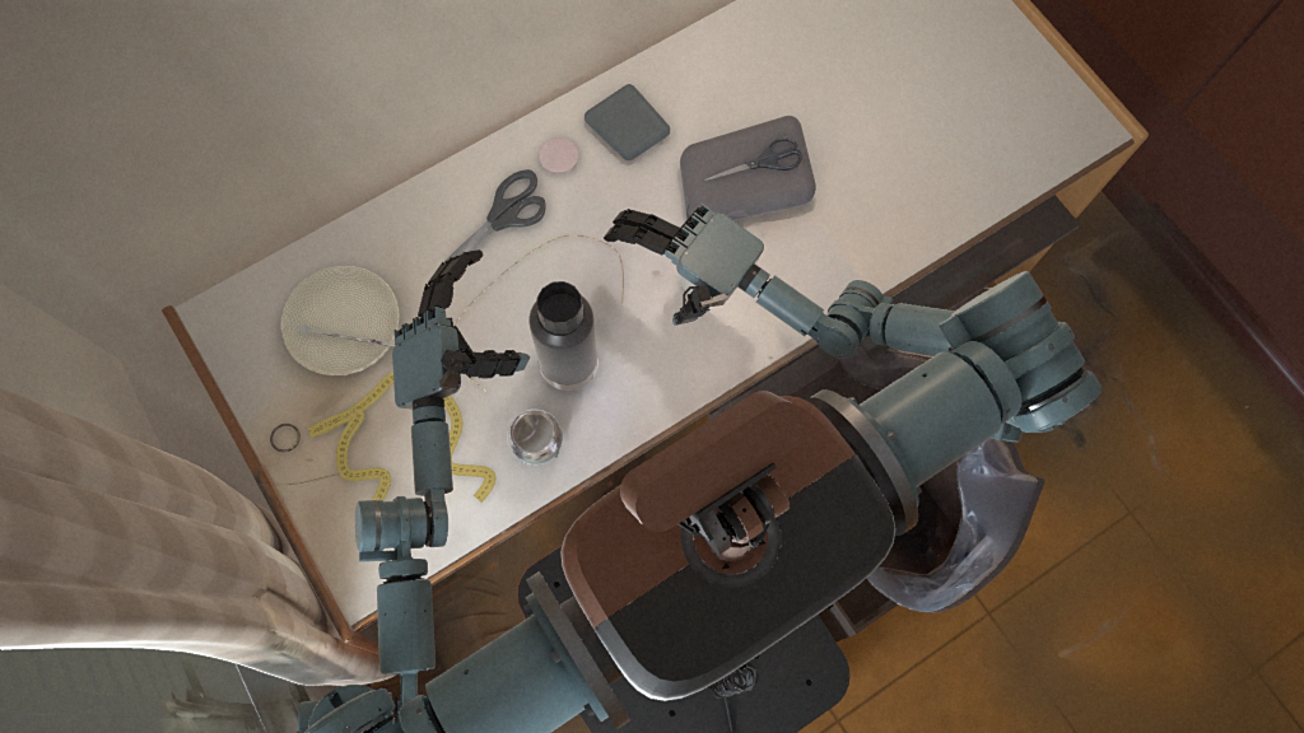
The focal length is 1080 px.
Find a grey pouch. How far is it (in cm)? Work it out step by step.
Position in the image: (765, 190)
Edge pixels: (682, 187), (808, 157)
Apparent size = sqrt((808 - 682)^2 + (187 - 157)^2) = 130 px
Real size: about 21.5 cm
Distance from the camera = focal length * real size / apparent size = 1080 * 21.5 / 130 = 178.6 cm
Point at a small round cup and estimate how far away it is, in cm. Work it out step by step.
Position in the image: (540, 444)
Edge pixels: (526, 411), (543, 463)
Apparent size = sqrt((543 - 526)^2 + (463 - 411)^2) = 55 px
Real size: about 8.3 cm
Distance from the camera = focal length * real size / apparent size = 1080 * 8.3 / 55 = 163.0 cm
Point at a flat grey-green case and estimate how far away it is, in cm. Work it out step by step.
Position in the image: (620, 126)
Edge pixels: (604, 98), (649, 148)
Apparent size = sqrt((649 - 604)^2 + (148 - 98)^2) = 67 px
Real size: about 12.0 cm
Distance from the camera = focal length * real size / apparent size = 1080 * 12.0 / 67 = 193.4 cm
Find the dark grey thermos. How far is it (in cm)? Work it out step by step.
Position in the image: (560, 360)
Edge pixels: (533, 343), (594, 328)
Apparent size = sqrt((594 - 533)^2 + (343 - 328)^2) = 63 px
Real size: about 9.1 cm
Distance from the camera = focal length * real size / apparent size = 1080 * 9.1 / 63 = 156.0 cm
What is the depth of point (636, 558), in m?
0.98
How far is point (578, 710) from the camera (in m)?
1.02
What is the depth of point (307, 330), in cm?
171.5
